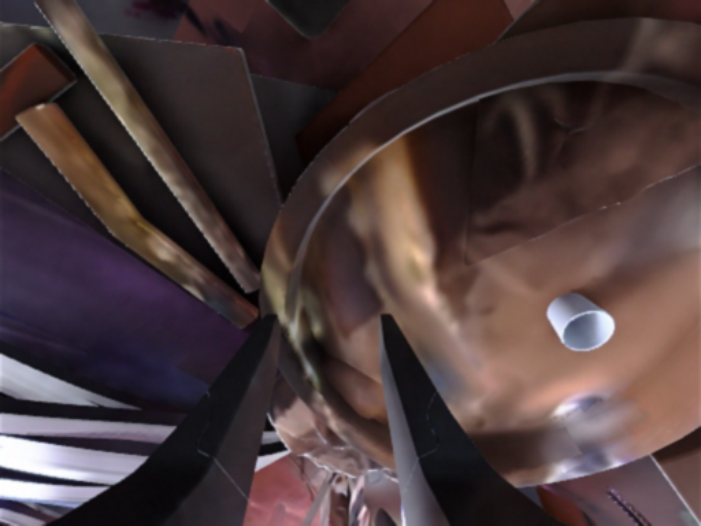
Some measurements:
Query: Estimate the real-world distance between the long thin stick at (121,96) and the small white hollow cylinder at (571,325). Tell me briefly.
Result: Approximately 245mm.
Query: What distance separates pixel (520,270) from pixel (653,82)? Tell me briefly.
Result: About 79mm.
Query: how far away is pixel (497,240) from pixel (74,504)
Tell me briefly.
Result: They're about 478mm apart.
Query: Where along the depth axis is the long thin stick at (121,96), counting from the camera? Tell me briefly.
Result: I'd estimate 159mm.
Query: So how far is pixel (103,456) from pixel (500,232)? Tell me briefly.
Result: approx 245mm
